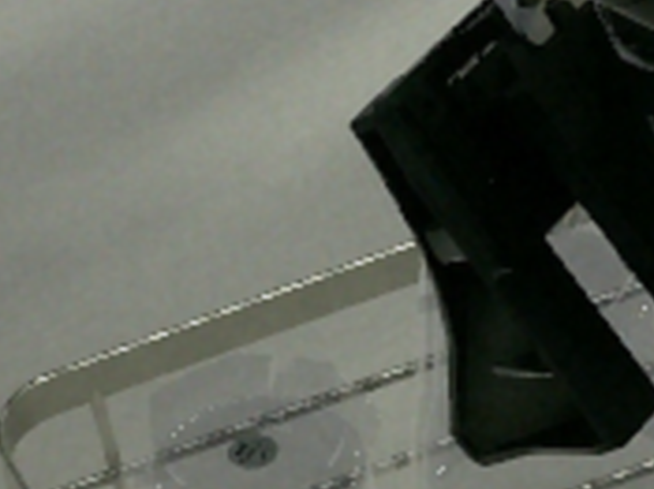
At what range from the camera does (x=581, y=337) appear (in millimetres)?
1085

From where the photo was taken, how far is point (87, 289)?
1384mm

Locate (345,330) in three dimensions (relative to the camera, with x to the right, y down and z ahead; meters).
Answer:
(0.005, 0.025, 1.359)

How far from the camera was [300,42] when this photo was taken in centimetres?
146.6

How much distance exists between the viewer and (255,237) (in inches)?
54.93

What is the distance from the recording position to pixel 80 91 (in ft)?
4.78

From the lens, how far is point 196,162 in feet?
4.68

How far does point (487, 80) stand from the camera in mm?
1066

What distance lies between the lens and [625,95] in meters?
1.07

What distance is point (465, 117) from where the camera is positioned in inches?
42.40
